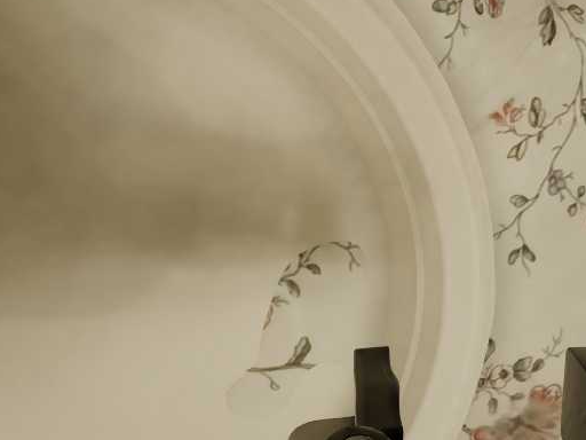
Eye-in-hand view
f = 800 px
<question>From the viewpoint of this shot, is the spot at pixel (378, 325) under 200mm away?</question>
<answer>No.</answer>
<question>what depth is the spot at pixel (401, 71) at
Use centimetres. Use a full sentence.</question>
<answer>The camera sees the spot at pixel (401, 71) at a depth of 21.9cm.</answer>
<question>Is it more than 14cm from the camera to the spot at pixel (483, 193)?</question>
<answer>Yes.</answer>
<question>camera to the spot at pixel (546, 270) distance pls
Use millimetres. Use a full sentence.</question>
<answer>The camera sees the spot at pixel (546, 270) at a depth of 266mm.</answer>
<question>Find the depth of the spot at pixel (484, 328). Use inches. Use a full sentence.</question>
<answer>The spot at pixel (484, 328) lies at roughly 9.6in from the camera.</answer>
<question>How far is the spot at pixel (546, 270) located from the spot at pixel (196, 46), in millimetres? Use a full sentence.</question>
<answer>The spot at pixel (546, 270) and the spot at pixel (196, 46) are 136mm apart.</answer>
